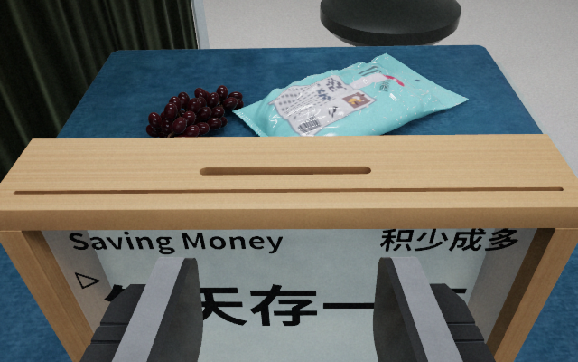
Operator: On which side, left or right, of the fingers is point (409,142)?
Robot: right
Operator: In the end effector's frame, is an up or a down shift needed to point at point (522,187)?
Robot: down
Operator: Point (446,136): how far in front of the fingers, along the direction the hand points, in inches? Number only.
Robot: 4.8
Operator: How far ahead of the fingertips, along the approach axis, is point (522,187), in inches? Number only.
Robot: 3.5
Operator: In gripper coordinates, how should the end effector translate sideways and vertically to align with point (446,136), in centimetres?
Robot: right: 6.8, down: 1.0
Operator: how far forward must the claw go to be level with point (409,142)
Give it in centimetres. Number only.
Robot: 11.8
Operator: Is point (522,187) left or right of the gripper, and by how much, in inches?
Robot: right: 3.5
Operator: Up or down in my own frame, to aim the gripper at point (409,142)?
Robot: down
